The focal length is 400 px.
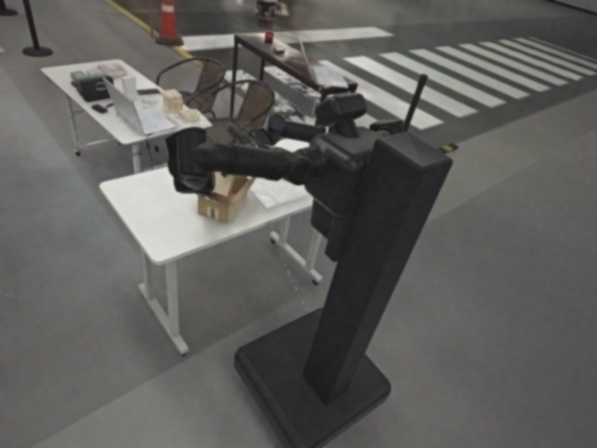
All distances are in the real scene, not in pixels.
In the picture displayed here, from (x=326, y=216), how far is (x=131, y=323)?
142.5 centimetres

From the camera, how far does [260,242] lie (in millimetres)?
2870

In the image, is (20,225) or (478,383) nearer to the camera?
(478,383)

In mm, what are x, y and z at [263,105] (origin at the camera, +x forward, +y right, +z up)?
(3213, -279, 942)

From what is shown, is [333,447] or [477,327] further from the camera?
[477,327]

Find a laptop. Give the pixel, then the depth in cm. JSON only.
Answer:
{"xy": [158, 122], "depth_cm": 252.6}

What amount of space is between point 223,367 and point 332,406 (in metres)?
0.628

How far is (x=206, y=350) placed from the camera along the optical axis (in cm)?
215.1

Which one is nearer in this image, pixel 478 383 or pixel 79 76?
pixel 478 383

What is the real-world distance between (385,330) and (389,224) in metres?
1.469

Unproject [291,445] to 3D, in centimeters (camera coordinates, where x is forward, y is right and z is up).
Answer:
(165.2, -2.9, -91.0)

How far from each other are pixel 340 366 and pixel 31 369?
4.882 ft

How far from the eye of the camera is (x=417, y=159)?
41.84 inches

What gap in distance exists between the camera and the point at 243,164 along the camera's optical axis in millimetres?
1065

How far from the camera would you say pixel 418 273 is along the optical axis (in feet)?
9.489

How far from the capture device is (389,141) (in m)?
1.119

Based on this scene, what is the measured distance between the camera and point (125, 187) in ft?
6.012

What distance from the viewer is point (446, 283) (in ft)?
9.404
